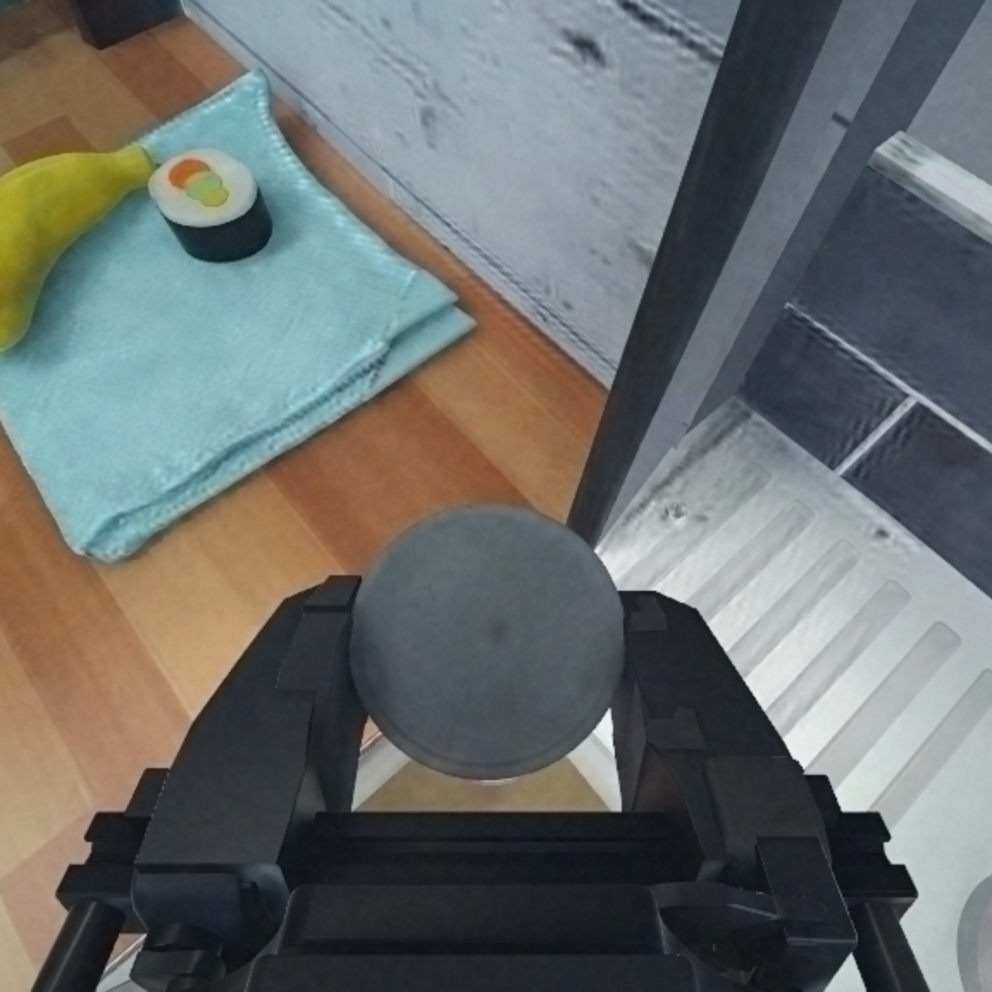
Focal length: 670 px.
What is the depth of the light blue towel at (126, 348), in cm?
23.3
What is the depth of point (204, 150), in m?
0.24
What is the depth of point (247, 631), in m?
0.20
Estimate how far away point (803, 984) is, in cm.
6.8
